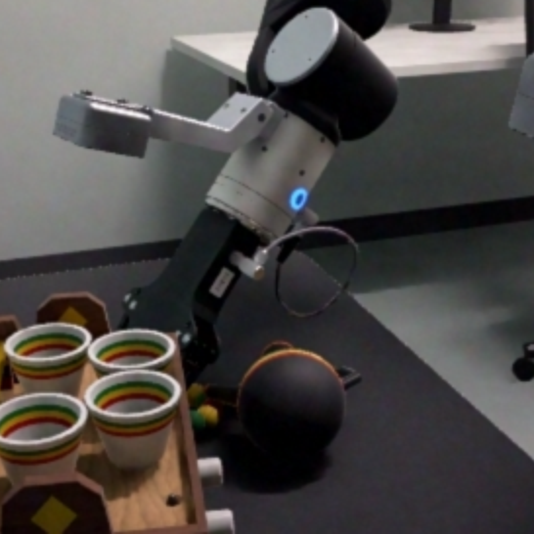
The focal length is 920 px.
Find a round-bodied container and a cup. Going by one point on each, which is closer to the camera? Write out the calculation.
Round-bodied container: pixel (276, 396), depth: about 54.3 cm
Cup: pixel (40, 349), depth: about 44.6 cm
Comparison: 44.6 < 54.3
Answer: cup
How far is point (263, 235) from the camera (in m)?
0.59
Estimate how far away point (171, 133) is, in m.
0.54
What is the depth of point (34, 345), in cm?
44.4
